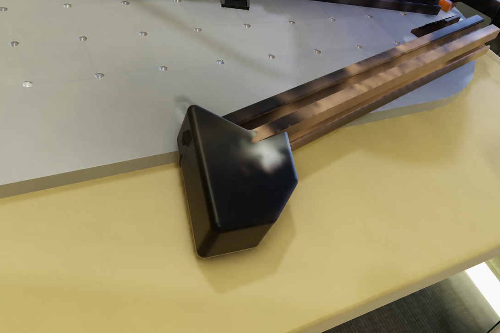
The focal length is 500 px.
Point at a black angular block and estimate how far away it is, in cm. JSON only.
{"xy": [222, 199], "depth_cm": 22.8}
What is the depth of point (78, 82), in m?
0.295
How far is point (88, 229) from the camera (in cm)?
24.0
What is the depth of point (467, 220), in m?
0.303
